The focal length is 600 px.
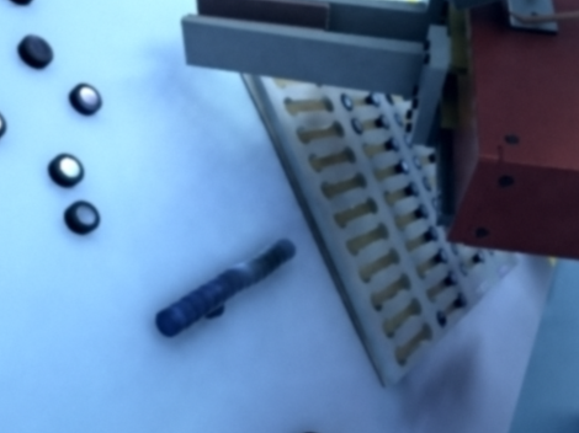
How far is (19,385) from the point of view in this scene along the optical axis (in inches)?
6.71

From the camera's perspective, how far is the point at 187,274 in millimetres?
232

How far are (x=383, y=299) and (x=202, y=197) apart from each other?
0.125 m

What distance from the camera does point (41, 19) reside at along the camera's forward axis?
0.748ft

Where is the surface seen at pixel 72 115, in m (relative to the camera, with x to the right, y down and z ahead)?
(-0.078, -0.036, 0.221)

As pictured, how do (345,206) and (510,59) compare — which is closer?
(510,59)

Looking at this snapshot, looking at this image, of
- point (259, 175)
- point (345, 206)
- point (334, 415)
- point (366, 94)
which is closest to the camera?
point (334, 415)

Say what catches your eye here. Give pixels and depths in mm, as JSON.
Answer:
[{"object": "small dark cylinder", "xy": [63, 164], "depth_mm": 205}]

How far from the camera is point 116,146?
23.1cm

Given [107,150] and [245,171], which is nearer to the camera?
[107,150]

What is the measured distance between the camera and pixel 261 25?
0.239 meters

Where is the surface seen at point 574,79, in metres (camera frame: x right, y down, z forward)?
(0.097, -0.046, 0.207)

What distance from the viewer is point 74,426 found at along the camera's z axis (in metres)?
0.177

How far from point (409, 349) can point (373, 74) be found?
6.21 inches

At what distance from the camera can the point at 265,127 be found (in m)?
0.305

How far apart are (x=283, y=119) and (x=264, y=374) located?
131 mm

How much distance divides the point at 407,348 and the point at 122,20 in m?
0.214

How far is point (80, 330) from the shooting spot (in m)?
0.191
